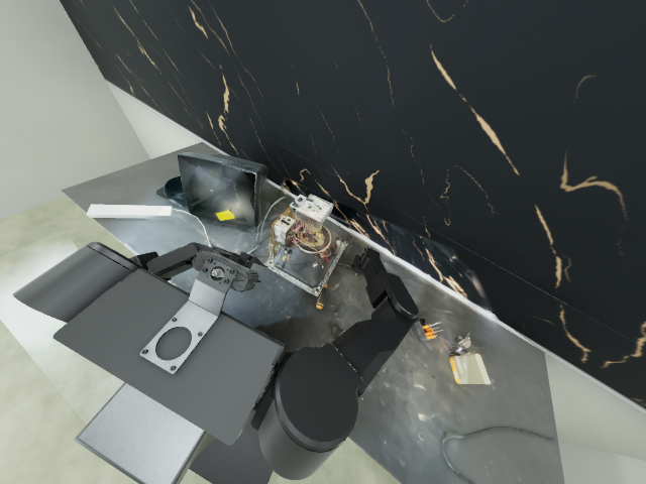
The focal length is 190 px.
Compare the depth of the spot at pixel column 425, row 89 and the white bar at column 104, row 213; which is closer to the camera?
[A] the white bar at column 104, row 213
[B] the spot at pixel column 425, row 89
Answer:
[B]
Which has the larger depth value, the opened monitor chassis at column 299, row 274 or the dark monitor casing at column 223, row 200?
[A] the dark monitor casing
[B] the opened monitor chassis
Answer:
[A]
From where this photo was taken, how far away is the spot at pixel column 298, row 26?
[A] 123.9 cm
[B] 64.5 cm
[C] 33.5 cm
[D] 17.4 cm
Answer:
[B]
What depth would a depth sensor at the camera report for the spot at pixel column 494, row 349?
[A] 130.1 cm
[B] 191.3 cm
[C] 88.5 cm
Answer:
[C]
